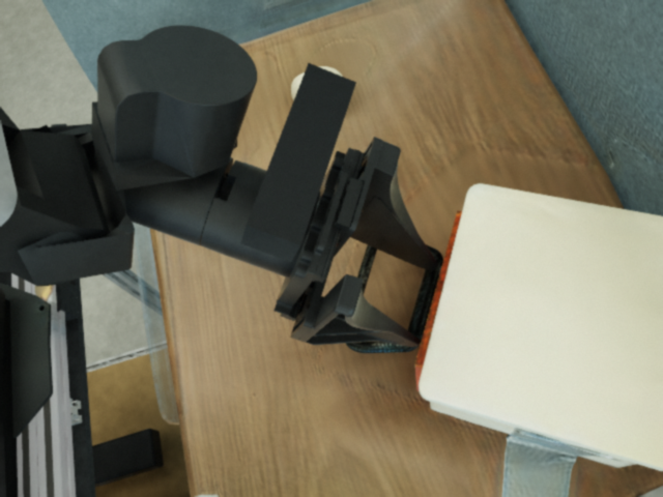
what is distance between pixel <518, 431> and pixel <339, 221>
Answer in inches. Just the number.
8
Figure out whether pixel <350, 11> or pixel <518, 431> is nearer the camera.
pixel <518, 431>
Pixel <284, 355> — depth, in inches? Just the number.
18
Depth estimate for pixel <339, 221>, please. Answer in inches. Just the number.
12
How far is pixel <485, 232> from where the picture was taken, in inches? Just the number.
15
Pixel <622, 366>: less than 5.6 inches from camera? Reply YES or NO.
NO
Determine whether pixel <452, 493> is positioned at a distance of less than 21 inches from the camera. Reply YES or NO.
YES
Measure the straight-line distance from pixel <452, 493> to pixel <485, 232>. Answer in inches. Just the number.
7
